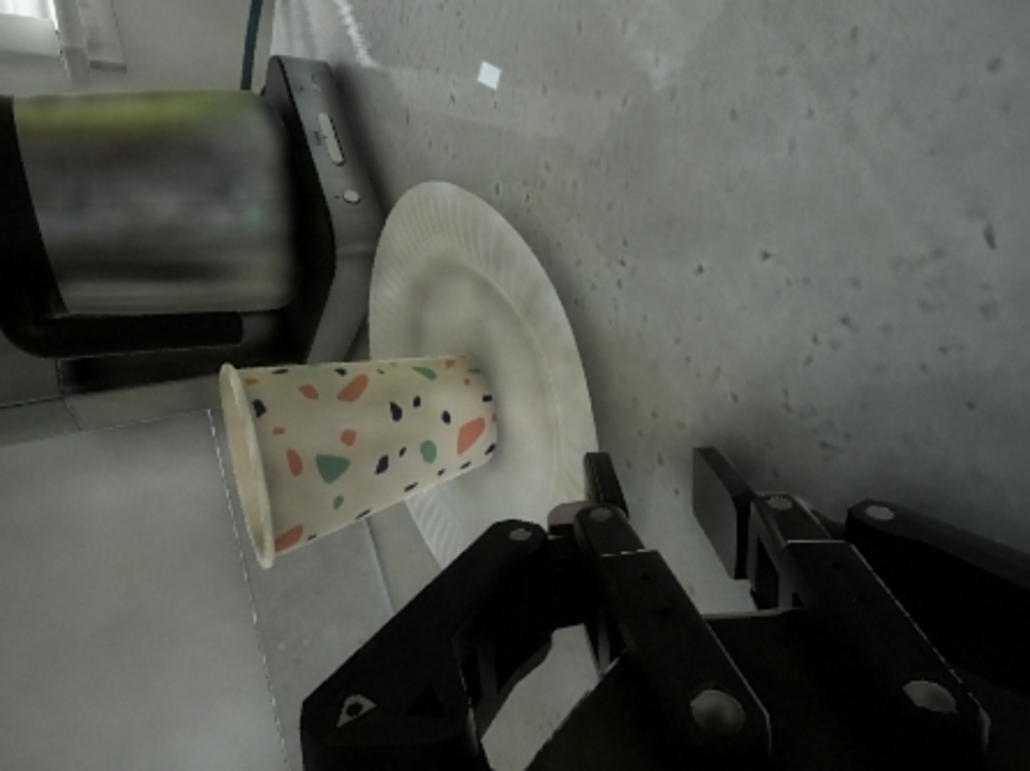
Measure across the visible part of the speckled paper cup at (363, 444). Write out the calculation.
Actual span ~ 13.2 cm
Edges: (233, 468), (496, 420)
Span in the image = sqrt((496 - 233)**2 + (468 - 420)**2) = 267 px
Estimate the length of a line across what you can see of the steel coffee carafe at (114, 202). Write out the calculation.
Actual span ~ 15.5 cm
Edges: (114, 92), (114, 354)
Span in the image = 354 - 92 = 262 px
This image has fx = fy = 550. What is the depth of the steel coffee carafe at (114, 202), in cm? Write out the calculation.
Distance = focal length * actual span / span in the image = 550 * 15.5 / 262 = 32.5 cm
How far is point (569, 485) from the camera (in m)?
0.224
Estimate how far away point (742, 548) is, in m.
0.130
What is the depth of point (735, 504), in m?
0.129
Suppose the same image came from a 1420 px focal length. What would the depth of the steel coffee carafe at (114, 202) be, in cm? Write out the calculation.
Distance = focal length * actual span / span in the image = 1420 * 15.5 / 262 = 84.0 cm
